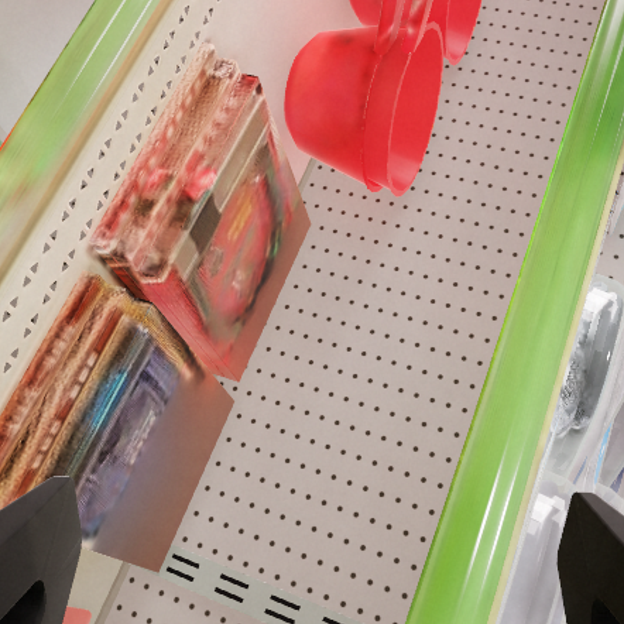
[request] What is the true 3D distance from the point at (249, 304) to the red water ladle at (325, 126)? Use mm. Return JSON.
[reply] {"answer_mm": 185}
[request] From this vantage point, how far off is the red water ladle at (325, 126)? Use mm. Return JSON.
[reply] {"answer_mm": 721}
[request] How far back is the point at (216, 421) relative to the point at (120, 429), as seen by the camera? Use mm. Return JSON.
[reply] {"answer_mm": 159}
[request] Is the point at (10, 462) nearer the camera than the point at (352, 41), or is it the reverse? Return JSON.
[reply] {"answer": "point at (10, 462)"}
